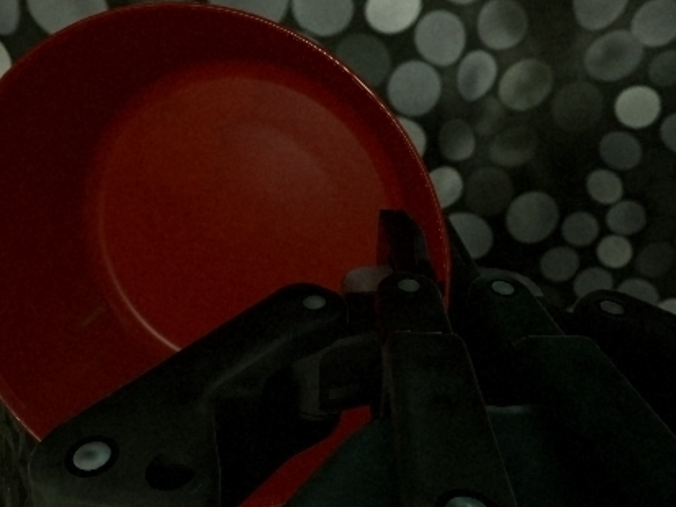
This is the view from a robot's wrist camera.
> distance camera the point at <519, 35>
The z-distance from the camera to the point at <519, 35> is 0.327 metres.
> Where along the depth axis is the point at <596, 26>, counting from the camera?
The point at <596, 26> sits 0.325 metres from the camera.
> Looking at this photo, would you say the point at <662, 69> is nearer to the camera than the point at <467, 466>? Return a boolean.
false
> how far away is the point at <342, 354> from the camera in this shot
The camera depth at the point at <342, 354> is 0.118 metres.
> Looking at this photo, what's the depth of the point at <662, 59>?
The camera sees the point at <662, 59> at a depth of 0.332 metres.
